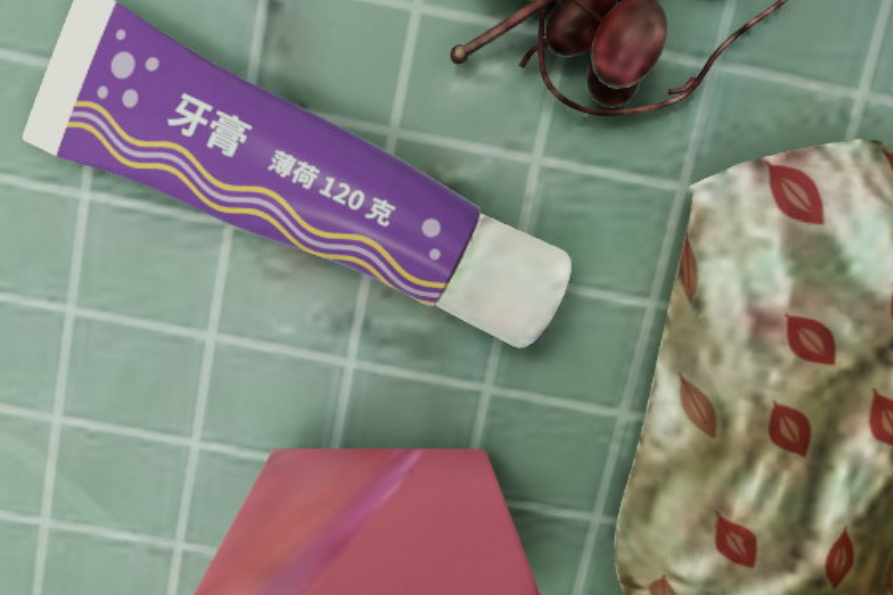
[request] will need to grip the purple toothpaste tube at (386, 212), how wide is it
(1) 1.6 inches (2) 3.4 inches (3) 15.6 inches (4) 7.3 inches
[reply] 1
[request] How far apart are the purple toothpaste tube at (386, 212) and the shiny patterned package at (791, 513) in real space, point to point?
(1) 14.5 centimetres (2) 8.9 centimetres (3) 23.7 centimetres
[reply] 1
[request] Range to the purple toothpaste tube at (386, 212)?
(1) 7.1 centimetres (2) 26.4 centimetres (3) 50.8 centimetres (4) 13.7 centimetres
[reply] 4
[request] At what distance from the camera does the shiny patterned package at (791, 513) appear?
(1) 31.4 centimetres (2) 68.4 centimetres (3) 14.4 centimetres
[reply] 3
